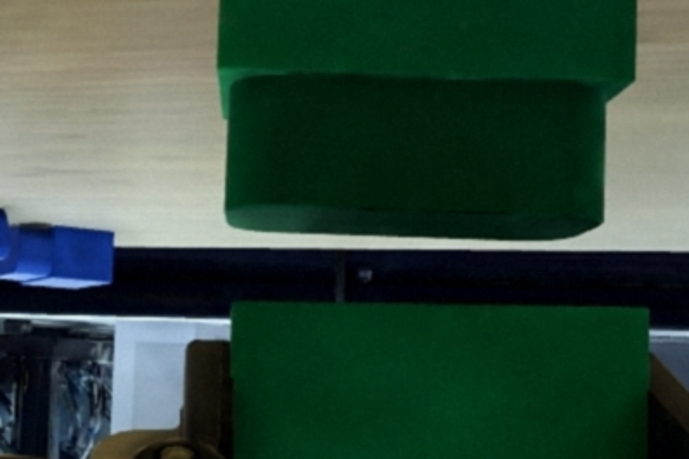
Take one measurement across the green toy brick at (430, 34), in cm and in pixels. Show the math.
Physical size ≈ 6.3 cm
Endpoints: (218, 30), (636, 39)
Apparent size = √((636 - 218)² + (39 - 30)²) = 418 px
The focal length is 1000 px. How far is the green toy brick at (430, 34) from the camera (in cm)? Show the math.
Distance = focal length × physical size / apparent size = 1000 × 6.3 / 418 = 15.1 cm
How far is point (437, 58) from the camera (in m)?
0.150
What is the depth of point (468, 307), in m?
0.150
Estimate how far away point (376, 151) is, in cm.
15.1
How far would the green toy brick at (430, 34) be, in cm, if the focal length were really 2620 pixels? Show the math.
Distance = focal length × physical size / apparent size = 2620 × 6.3 / 418 = 39.5 cm
